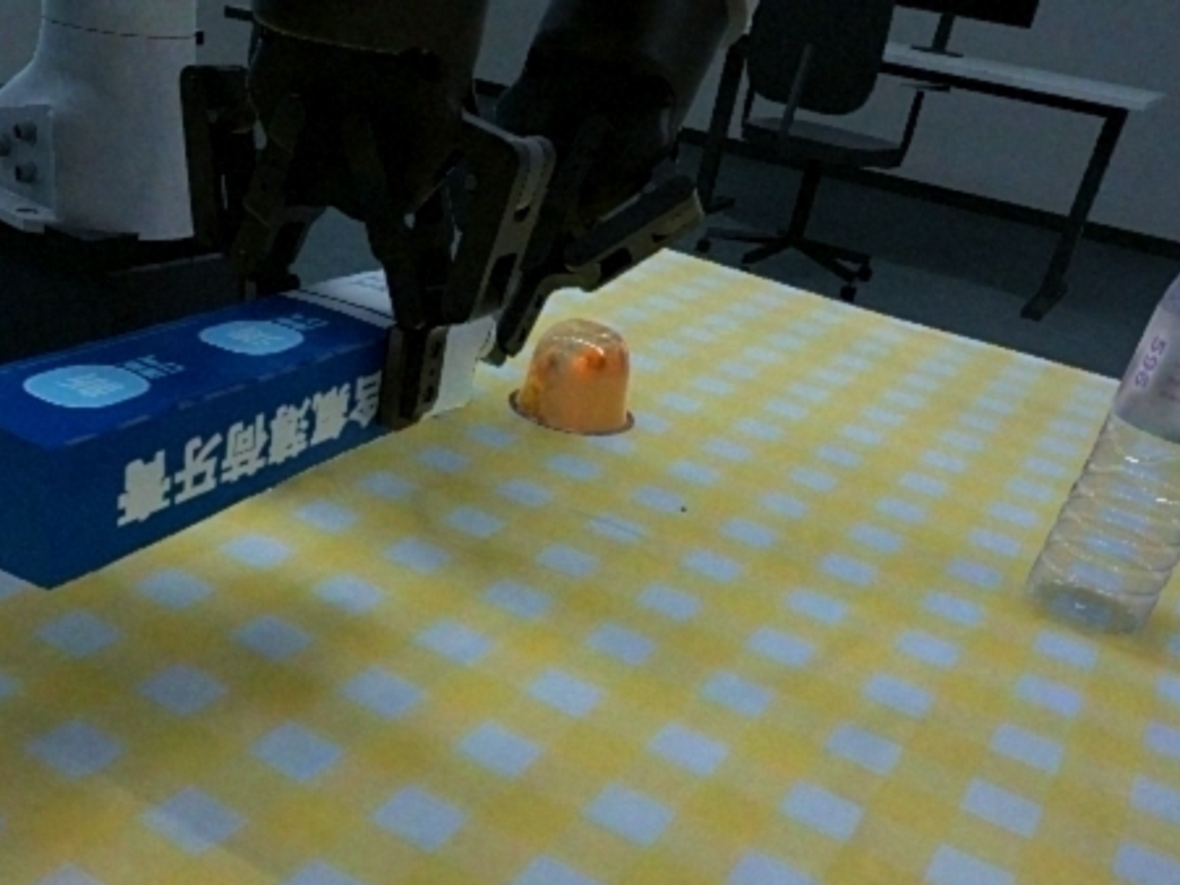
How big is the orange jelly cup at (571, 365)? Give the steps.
True span ≈ 7.2 cm
Opposite edges: (571, 318), (571, 432)
Apparent span = 432 - 318 = 114 px
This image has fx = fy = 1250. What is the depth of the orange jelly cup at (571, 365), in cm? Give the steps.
Distance from the camera = focal length · true span / apparent span = 1250 · 7.2 / 114 = 78.9 cm
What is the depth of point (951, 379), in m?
1.00
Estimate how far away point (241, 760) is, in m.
0.45
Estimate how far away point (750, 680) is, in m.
0.55
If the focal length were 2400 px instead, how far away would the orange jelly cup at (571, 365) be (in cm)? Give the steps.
Distance from the camera = focal length · true span / apparent span = 2400 · 7.2 / 114 = 151.6 cm
